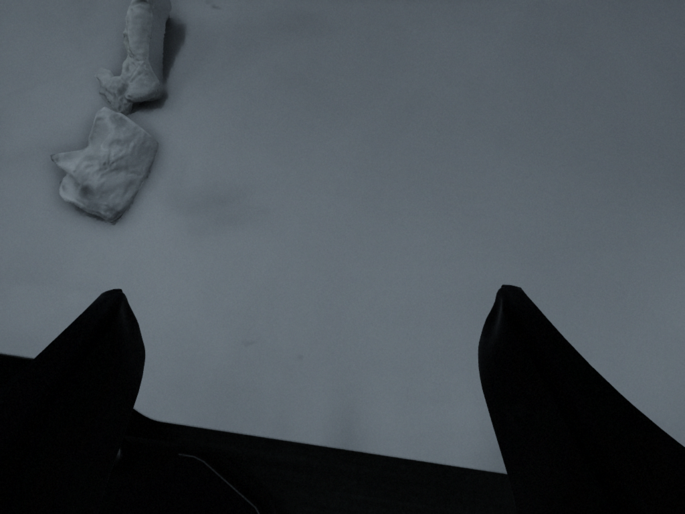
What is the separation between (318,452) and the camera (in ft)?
3.346

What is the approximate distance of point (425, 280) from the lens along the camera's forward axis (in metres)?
0.351

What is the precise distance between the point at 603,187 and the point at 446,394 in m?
0.186

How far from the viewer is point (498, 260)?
35.8cm

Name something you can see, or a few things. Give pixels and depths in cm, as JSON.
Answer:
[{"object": "white waste paper", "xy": [105, 184], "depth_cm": 33.7}]

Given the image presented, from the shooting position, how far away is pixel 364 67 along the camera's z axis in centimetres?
39.6

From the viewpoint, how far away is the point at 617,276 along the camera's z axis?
360 millimetres

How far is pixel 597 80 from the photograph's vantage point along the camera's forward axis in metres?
0.405

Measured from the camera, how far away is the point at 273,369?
0.328 meters

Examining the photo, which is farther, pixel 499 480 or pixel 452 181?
pixel 499 480

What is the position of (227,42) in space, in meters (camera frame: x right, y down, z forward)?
(-0.084, -0.158, 0.395)

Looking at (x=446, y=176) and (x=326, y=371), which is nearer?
(x=326, y=371)

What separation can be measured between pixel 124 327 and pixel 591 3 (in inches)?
17.82

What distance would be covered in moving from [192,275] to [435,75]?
0.742 ft

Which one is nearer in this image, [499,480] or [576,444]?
[576,444]

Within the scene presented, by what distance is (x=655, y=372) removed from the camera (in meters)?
0.342

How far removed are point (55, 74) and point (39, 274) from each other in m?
0.146

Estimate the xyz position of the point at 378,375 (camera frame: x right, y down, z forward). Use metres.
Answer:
(0.022, 0.073, 0.331)
